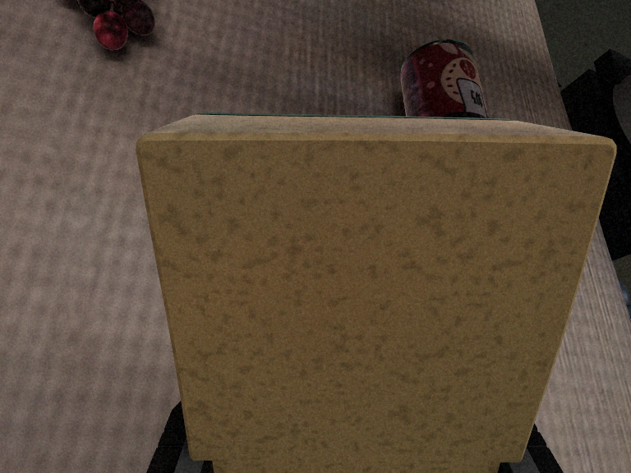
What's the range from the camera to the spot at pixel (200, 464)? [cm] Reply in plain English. The spot at pixel (200, 464) is at a depth of 8.4 cm.
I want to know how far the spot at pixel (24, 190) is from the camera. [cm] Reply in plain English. The spot at pixel (24, 190) appears at a camera distance of 19.7 cm.
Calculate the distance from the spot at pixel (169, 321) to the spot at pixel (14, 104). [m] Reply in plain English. Between the spot at pixel (169, 321) and the spot at pixel (14, 104), the distance is 0.201 m.
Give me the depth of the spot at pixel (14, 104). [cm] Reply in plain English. The spot at pixel (14, 104) is at a depth of 21.1 cm.
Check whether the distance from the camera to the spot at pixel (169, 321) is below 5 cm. no
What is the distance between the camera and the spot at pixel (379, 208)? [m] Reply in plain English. The spot at pixel (379, 208) lies at roughly 0.063 m from the camera.
